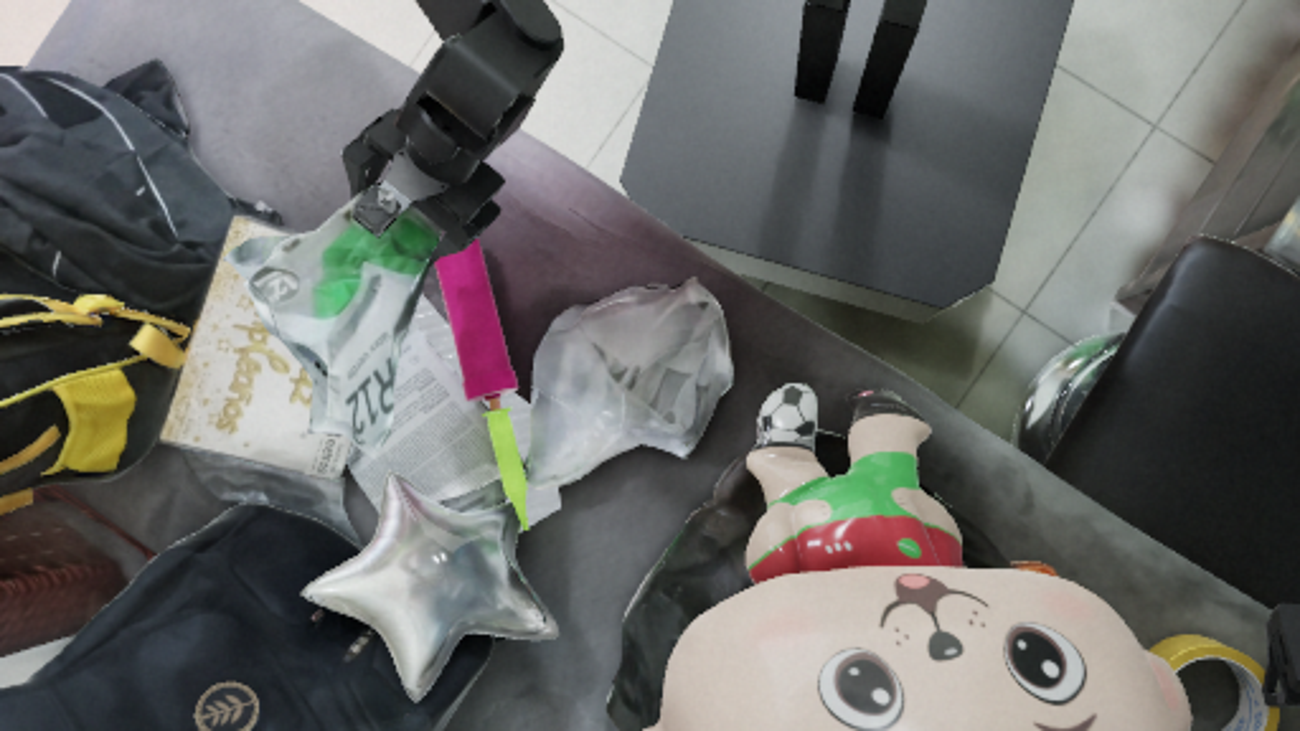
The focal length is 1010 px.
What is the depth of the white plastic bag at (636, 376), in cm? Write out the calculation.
Physical span: about 19.8 cm
Edges: (530, 400), (731, 356)
Span in pixels = sqrt((731 - 530)^2 + (400 - 356)^2) = 206 px
Distance = focal length * physical span / span in pixels = 1010 * 19.8 / 206 = 97.1 cm
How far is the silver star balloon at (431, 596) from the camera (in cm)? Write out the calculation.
Physical span: about 16.7 cm
Edges: (386, 644), (515, 509)
Span in pixels = sqrt((515 - 386)^2 + (644 - 509)^2) = 187 px
Distance = focal length * physical span / span in pixels = 1010 * 16.7 / 187 = 90.2 cm
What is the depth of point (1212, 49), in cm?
177.6
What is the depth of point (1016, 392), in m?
1.772
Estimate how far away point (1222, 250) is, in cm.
118.0
